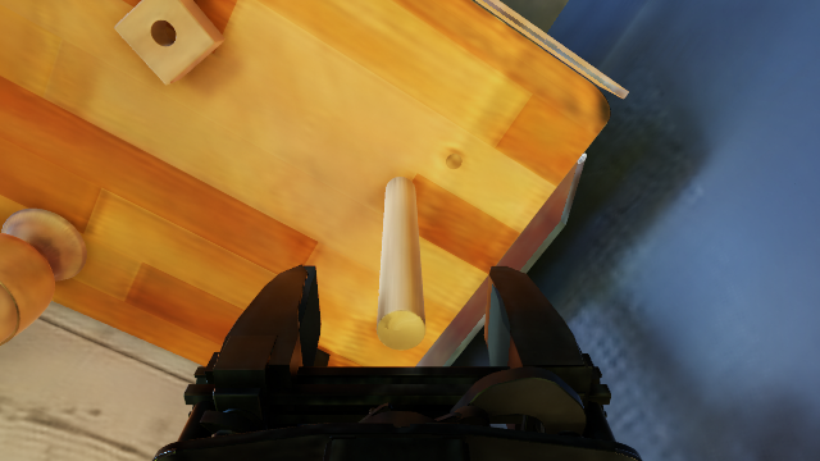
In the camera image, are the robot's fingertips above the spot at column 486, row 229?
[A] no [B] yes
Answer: [A] no
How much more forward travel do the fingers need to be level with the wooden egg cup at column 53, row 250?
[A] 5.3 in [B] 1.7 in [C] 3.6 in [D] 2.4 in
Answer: [C] 3.6 in
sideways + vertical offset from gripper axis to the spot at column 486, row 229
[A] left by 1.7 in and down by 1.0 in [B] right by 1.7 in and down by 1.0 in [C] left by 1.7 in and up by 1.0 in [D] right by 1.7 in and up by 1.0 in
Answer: [B] right by 1.7 in and down by 1.0 in
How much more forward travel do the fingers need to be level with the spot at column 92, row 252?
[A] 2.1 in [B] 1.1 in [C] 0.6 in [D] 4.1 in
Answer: [D] 4.1 in
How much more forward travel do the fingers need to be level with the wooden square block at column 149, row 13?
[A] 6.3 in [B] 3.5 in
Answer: [B] 3.5 in
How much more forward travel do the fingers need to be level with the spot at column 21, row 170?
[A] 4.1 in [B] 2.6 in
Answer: [A] 4.1 in
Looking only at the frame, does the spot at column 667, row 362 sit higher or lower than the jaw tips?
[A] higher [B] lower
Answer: [B] lower
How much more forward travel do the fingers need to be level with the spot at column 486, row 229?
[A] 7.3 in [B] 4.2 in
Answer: [B] 4.2 in
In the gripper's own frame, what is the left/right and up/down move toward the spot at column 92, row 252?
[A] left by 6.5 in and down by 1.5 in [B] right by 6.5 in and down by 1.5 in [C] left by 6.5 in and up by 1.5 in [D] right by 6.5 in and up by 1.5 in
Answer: [A] left by 6.5 in and down by 1.5 in
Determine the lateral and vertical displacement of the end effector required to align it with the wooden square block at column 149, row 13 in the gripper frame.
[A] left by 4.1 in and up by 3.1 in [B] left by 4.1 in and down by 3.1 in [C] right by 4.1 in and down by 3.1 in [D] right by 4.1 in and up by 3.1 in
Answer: [A] left by 4.1 in and up by 3.1 in
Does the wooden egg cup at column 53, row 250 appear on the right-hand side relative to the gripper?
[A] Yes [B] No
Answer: [B] No
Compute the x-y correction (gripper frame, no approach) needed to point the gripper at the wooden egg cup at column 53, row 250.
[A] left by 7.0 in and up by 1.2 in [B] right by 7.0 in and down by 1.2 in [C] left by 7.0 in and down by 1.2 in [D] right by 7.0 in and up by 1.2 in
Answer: [C] left by 7.0 in and down by 1.2 in
